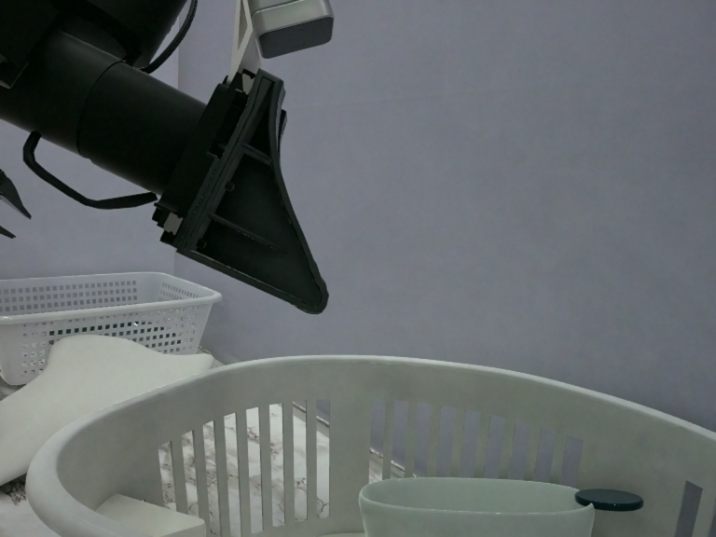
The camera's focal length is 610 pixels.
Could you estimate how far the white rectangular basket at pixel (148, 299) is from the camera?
114.2cm
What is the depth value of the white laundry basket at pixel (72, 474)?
32.8cm
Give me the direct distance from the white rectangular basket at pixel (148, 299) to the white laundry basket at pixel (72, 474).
85.0cm
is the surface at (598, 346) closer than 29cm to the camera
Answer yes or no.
No
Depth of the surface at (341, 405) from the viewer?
51.3cm
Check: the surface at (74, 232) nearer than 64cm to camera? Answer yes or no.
No
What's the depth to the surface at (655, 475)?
42.1cm
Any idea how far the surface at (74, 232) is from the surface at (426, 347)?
75.2cm
